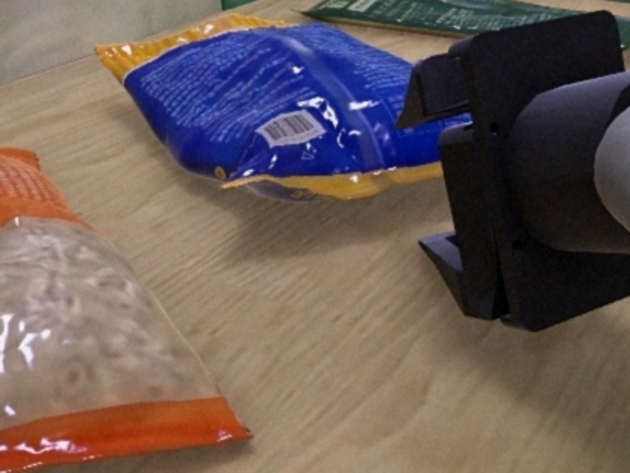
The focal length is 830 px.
How far off is the spot at (618, 78) from whoever took this picture?
Answer: Approx. 247mm.
What's the range from the camera to the spot at (494, 388)?
Answer: Approx. 296mm.
Work out how far the spot at (94, 266) is from the camera's viewpoint.
Answer: Approx. 313mm.
How far from the camera would you say the spot at (468, 203) is?
Answer: Approx. 291mm.
Give me the depth of the spot at (164, 200).
Answer: Approx. 438mm.
Please report the distance between the lens and the spot at (93, 347).
Answer: Approx. 270mm.
How far off is the spot at (123, 326) from the spot at (164, 200)?
Answer: Approx. 163mm.
